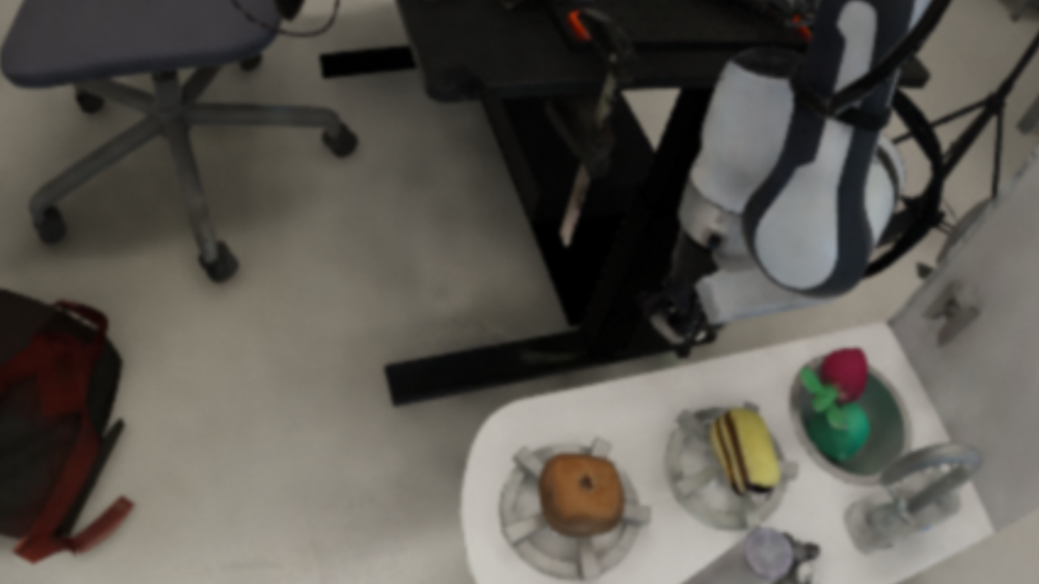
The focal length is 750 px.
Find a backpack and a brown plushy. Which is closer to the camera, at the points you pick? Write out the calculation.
Backpack: pixel (28, 430), depth ≈ 98.9 cm
Brown plushy: pixel (585, 501), depth ≈ 60.5 cm
Compare the depths: 60.5 < 98.9
Closer: brown plushy
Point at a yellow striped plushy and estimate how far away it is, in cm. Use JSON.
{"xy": [738, 442], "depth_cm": 67.1}
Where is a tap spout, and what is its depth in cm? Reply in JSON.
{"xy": [937, 452], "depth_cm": 59.3}
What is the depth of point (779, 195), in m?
0.49
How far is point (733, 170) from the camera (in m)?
0.59
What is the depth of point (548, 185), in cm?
134.9
